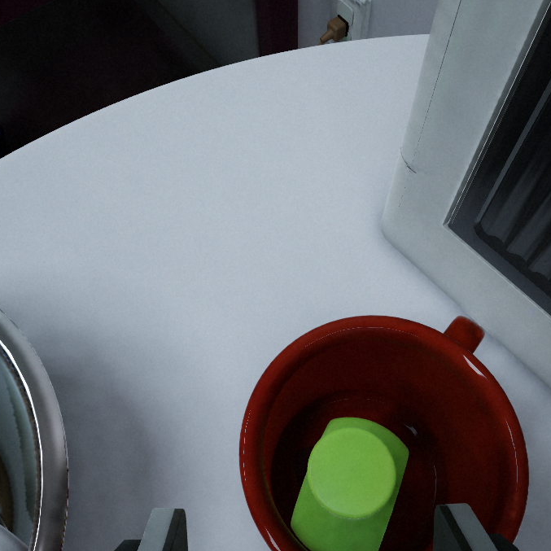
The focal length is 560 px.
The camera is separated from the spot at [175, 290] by 0.296 m.
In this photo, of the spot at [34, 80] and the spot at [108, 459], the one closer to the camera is the spot at [108, 459].
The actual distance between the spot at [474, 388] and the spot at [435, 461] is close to 0.076 m.
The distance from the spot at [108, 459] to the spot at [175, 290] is 0.088 m.
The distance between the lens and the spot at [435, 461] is 0.250 m.
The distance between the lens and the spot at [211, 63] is 1.292 m.
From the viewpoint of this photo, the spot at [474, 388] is 0.189 m away.
